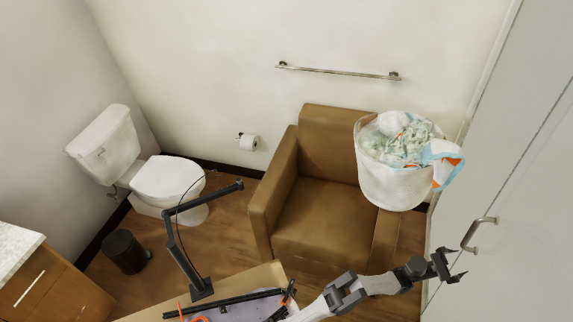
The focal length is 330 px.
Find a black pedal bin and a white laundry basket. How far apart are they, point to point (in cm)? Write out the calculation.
Black pedal bin: pixel (122, 251), depth ≈ 213.8 cm
White laundry basket: pixel (373, 182), depth ≈ 158.3 cm
Difference in the image plane ≈ 154.1 cm
Depth difference = 213.8 - 158.3 = 55.5 cm
Distance = sqrt(difference in the image plane^2 + depth difference^2) = sqrt(154.1^2 + 55.5^2) = 163.8 cm
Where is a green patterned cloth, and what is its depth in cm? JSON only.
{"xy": [419, 132], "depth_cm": 154.8}
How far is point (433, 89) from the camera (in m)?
1.741
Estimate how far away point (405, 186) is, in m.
1.492
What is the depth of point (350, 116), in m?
1.942
